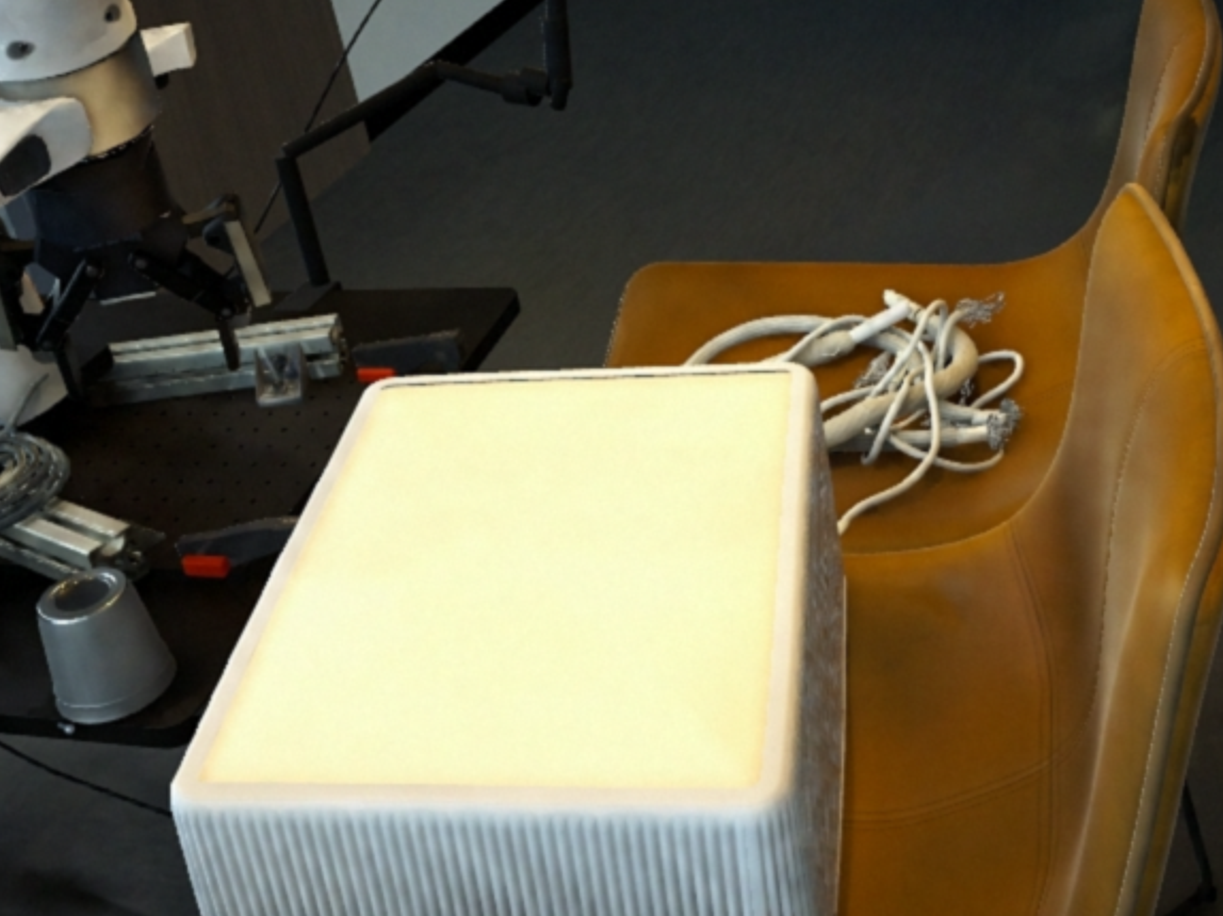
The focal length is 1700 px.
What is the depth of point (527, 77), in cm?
154.9
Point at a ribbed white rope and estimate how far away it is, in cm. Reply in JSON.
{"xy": [983, 429], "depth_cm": 119.9}
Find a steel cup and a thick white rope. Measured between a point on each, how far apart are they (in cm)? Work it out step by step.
Steel cup: at (133, 663), depth: about 105.6 cm
Thick white rope: at (900, 309), depth: about 133.3 cm
Gap in the image plane: about 57.3 cm
Depth gap = 133.3 - 105.6 = 27.7 cm
Distance = sqrt(gap in the image plane^2 + depth gap^2) = sqrt(57.3^2 + 27.7^2) = 63.6 cm
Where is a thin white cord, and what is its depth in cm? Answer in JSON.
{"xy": [932, 393], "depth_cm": 121.6}
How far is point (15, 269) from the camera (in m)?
0.900
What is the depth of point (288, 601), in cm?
85.0
